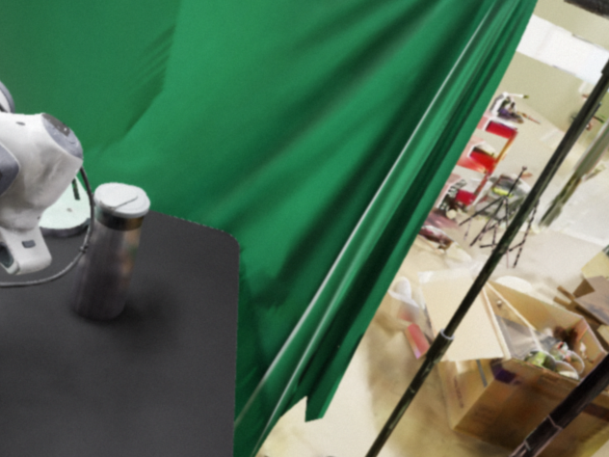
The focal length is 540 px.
The distance from the camera to the white lid located at x=104, y=196 comes out to 83 centimeters.
From the viewpoint of this photo, pixel x=86, y=158 is 143 centimeters away.
From where the picture was taken, pixel x=14, y=37 is about 144 centimeters away.
In this image, the depth of pixel x=196, y=348 is roughly 97 centimeters.
